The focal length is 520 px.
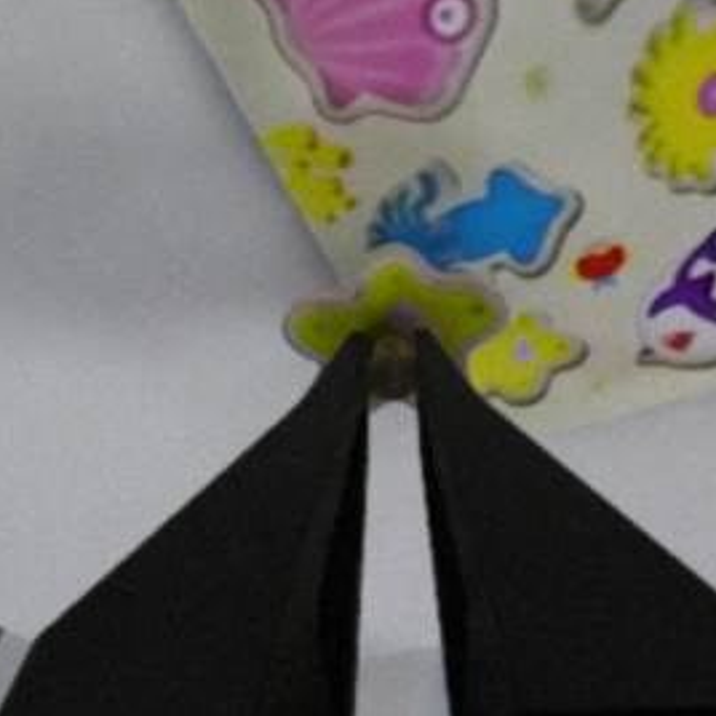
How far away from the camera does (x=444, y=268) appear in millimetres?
163

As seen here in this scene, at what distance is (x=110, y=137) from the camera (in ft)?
0.449

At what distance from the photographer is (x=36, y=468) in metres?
0.257

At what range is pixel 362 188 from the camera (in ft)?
0.453

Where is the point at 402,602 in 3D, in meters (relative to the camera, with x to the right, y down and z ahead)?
(0.033, 0.132, 0.365)

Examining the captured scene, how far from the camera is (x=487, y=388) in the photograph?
20.4 cm

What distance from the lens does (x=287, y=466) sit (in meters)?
0.067

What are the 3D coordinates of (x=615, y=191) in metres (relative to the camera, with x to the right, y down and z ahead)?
(0.076, -0.051, 0.136)

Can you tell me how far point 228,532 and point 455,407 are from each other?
34 millimetres

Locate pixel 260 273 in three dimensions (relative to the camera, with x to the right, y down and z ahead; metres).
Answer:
(-0.030, -0.034, 0.172)

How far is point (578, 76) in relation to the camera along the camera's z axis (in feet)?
0.368

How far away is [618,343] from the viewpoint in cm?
18.1

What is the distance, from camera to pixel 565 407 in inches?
8.11

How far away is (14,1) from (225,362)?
12.8 centimetres
